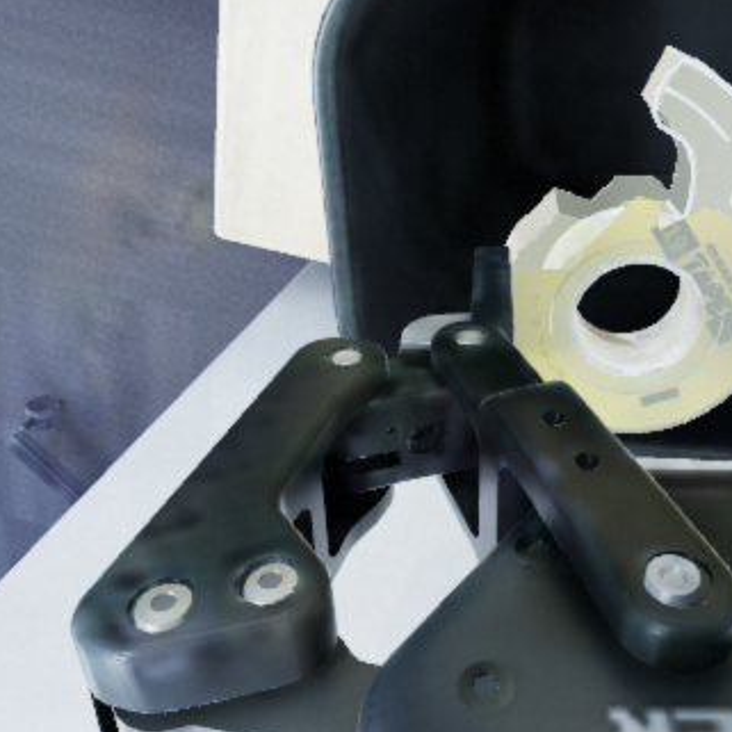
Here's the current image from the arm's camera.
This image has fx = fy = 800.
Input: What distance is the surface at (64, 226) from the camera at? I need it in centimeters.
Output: Around 147.7 cm.
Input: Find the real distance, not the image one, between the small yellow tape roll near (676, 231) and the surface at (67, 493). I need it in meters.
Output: Estimated: 1.619 m.
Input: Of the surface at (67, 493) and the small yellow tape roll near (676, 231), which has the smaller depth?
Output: The small yellow tape roll near (676, 231) is the nearer one.
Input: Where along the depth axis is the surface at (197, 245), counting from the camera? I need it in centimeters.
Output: Looks like 141.1 cm.
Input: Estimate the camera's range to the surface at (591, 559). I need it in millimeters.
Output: About 79 mm.
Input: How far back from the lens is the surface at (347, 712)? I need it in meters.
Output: Its depth is about 0.082 m.
